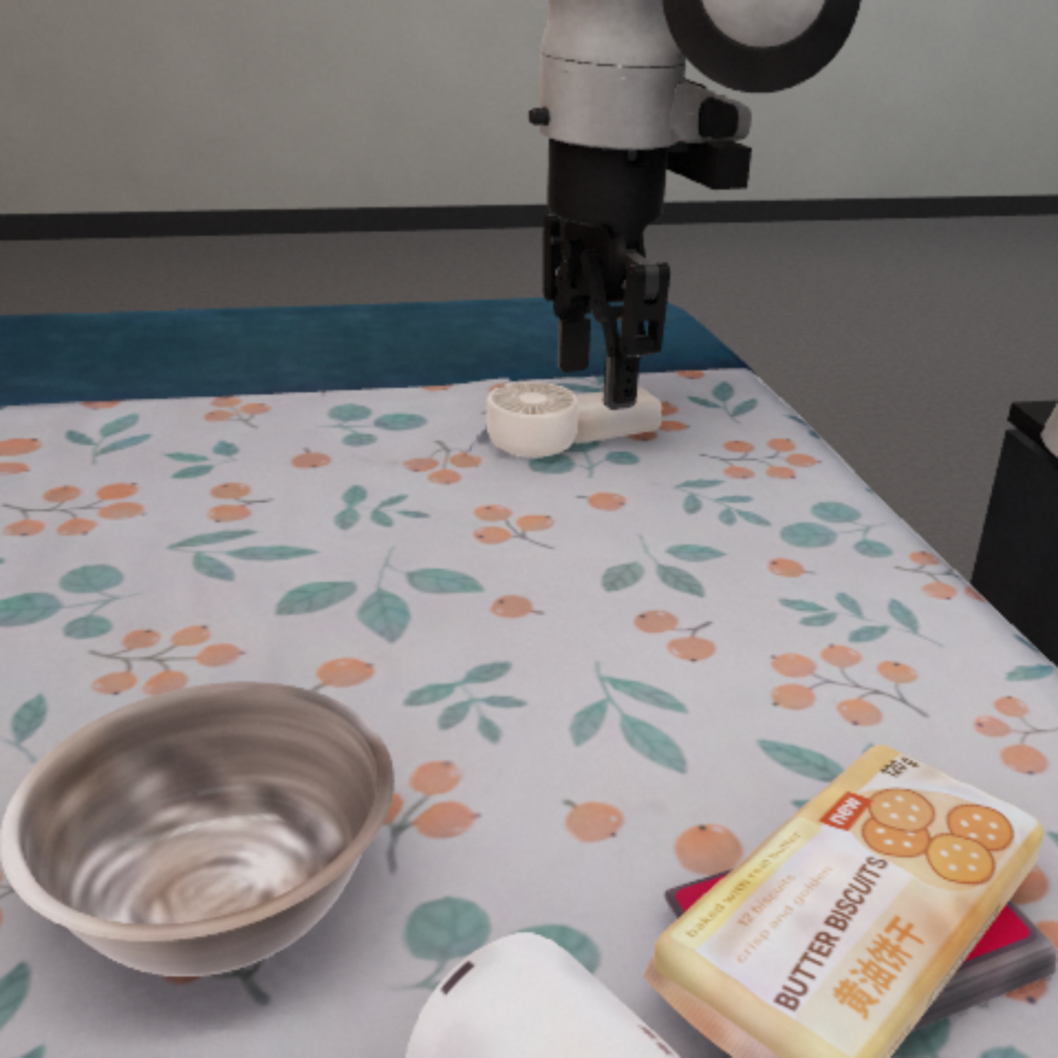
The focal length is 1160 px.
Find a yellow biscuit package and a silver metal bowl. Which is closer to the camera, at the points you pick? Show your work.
Yellow biscuit package: pixel (942, 867), depth ≈ 42.0 cm
Silver metal bowl: pixel (274, 770), depth ≈ 47.2 cm
Depths: 42.0 < 47.2
Closer to the camera: yellow biscuit package
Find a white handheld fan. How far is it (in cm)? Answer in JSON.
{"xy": [552, 419], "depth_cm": 76.5}
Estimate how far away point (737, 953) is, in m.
0.381
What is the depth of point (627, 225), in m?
0.718
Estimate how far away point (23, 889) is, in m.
0.369
